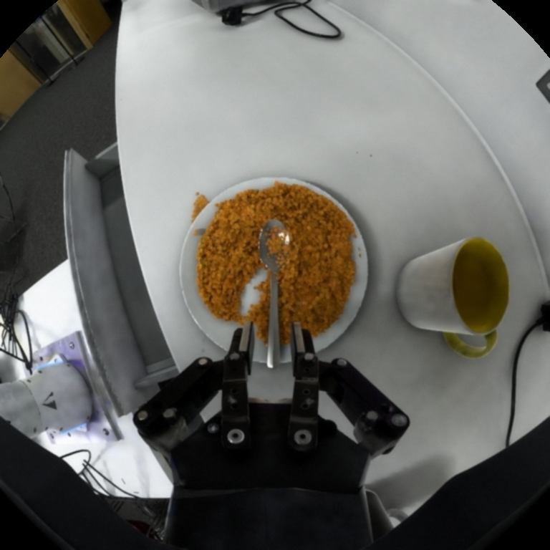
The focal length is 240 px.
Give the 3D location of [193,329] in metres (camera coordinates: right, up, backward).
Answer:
(-0.087, -0.058, -0.243)

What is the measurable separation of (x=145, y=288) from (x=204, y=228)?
11.65 inches

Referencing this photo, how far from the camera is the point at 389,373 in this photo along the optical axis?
0.230 metres

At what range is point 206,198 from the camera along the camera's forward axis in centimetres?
26.1

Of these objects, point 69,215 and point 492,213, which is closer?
point 492,213

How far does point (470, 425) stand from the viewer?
0.213 meters

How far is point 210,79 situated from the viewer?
29.1cm

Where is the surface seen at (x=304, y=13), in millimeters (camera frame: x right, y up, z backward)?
(70, 618, -325)

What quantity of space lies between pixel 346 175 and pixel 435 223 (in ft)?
0.418

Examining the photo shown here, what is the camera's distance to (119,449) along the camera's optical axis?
354 millimetres

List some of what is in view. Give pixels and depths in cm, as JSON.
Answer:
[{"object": "plate", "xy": [240, 283], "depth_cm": 24.2}, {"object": "silver spoon", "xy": [274, 356], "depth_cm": 21.5}]

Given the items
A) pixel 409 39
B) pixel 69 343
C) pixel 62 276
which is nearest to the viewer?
pixel 409 39

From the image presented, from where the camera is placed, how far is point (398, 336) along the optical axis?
0.235 m

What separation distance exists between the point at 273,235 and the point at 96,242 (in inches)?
16.78

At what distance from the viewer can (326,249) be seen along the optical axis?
0.776 feet

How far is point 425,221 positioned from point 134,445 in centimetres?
64.7

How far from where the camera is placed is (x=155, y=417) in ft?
0.291

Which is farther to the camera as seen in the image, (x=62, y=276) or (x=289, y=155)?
(x=62, y=276)
